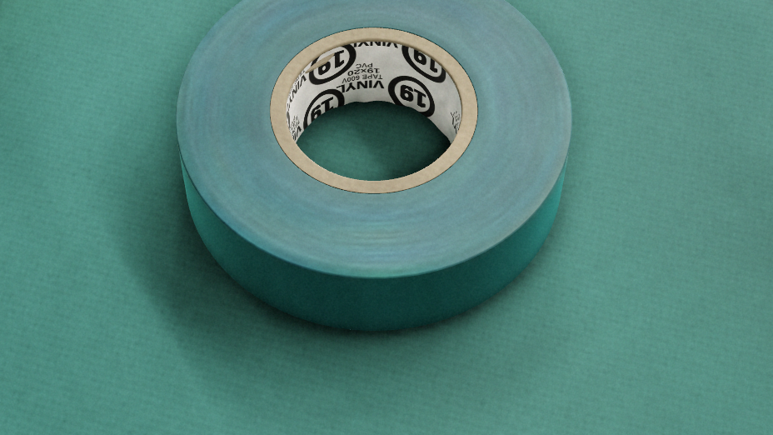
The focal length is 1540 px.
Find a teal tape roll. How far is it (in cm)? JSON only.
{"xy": [366, 276], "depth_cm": 26.1}
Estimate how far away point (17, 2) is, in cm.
32.3
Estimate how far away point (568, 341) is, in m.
0.276
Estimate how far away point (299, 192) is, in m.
0.271
